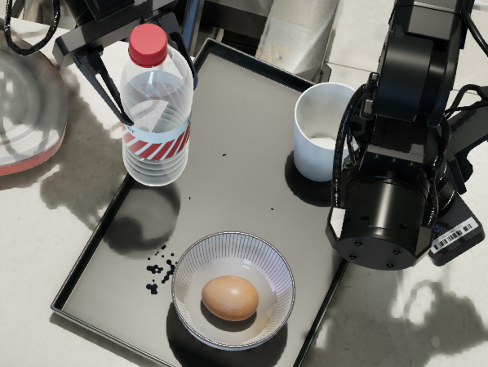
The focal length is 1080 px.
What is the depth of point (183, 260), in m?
1.026
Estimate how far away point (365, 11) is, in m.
2.245
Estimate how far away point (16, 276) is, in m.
1.083
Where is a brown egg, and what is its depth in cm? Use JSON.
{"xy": [228, 292], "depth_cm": 101.6}
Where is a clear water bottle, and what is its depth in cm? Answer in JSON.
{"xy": [161, 119], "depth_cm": 92.7}
